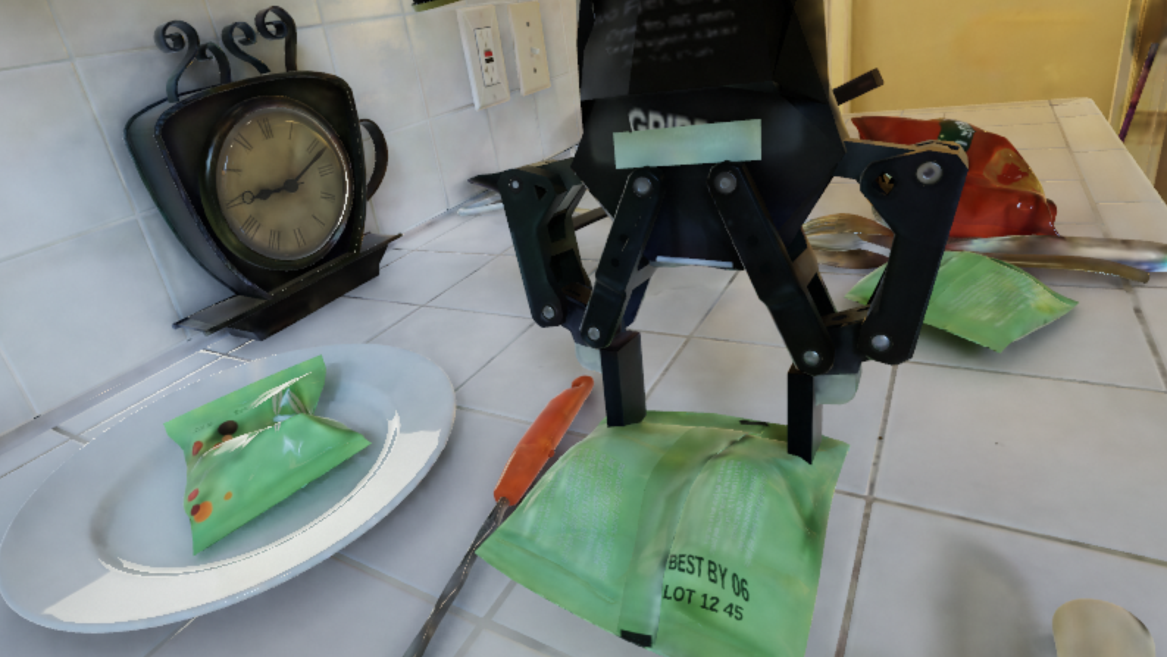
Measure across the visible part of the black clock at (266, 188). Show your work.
Real span: about 23.3 cm
Edges: (224, 26), (301, 318)
Span in the image = sqrt((301 - 224)^2 + (318 - 26)^2) = 302 px
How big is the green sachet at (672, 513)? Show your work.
Real span: about 8.2 cm
Edges: (555, 462), (819, 578)
Span in the image = sqrt((819 - 555)^2 + (578 - 462)^2) = 288 px
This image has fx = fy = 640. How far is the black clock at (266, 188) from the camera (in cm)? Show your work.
Depth = focal length * real span / span in the image = 640 * 23.3 / 302 = 49.4 cm
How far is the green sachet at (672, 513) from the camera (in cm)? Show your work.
Depth = focal length * real span / span in the image = 640 * 8.2 / 288 = 18.2 cm
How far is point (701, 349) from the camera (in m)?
0.384
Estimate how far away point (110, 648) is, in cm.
25.0
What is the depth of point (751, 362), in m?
0.362
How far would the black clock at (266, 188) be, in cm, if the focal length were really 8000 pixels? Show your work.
Depth = focal length * real span / span in the image = 8000 * 23.3 / 302 = 617.2 cm
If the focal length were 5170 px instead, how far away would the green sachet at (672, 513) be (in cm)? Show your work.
Depth = focal length * real span / span in the image = 5170 * 8.2 / 288 = 147.2 cm
